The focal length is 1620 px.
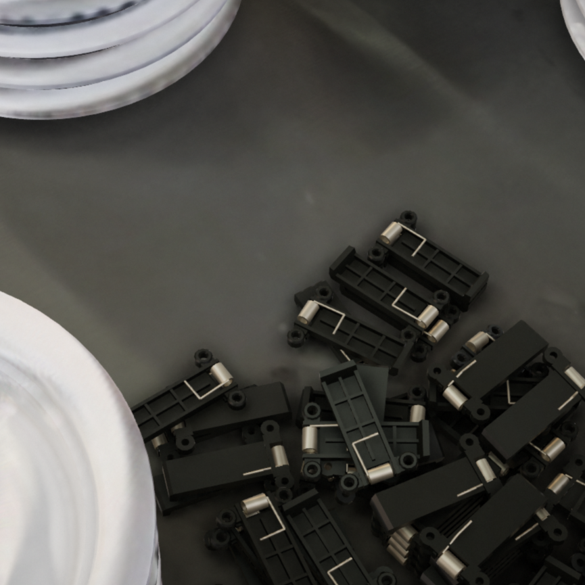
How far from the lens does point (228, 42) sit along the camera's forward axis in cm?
76.6

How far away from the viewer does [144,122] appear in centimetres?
73.8

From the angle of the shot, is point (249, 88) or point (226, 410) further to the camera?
point (249, 88)

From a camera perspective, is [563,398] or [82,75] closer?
[563,398]

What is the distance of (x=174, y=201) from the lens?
715 mm

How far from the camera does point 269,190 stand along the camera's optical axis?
2.361 ft

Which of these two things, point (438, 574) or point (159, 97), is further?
point (159, 97)

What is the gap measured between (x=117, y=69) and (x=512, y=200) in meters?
0.183

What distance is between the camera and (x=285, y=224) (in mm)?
710

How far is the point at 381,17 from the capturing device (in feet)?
2.550

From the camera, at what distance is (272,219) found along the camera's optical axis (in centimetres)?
71.1

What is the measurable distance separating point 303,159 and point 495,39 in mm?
117

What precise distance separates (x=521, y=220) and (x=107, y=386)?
0.920 ft

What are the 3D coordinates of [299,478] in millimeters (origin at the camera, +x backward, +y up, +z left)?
(-637, -73, -3)

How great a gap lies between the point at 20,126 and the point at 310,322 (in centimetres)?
16.6

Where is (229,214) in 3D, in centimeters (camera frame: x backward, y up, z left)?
(-71.2, 3.4, 2.8)

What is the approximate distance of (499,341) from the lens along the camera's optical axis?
646 millimetres
